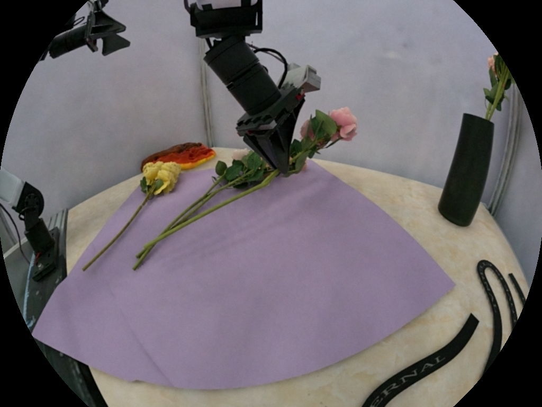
Query: In this picture, how far from the camera is the white peony spray near x=228, y=174?
Options: 15.4cm | 42.9cm | 25.7cm | 71.4cm
Result: 42.9cm
Query: Is the yellow flowers near x=149, y=170 in front of the pink flowers near x=312, y=141, as seen from the camera?
Options: Yes | No
Result: No
Query: How far is the black vase near x=456, y=207 from where the picture was taken?
Options: 35.0cm | 23.4cm
Result: 23.4cm
Query: Estimate how far the white peony spray near x=228, y=174 lies from the black vase near x=456, y=207 in the physical scene.
Options: 76.8cm | 49.8cm | 183.1cm | 118.6cm
Result: 49.8cm
Query: Is the spot at pixel x=218, y=280 in front of the spot at pixel x=277, y=330, as seen from the camera?
Options: No | Yes
Result: No
Query: How far away does the spot at pixel x=349, y=348 sit from the point where this was shot?
Options: 7.7cm | 11.6cm
Result: 11.6cm
Query: what depth is the spot at pixel x=283, y=400 at
Options: 8.6cm | 14.7cm | 2.9cm | 5.0cm
Result: 8.6cm
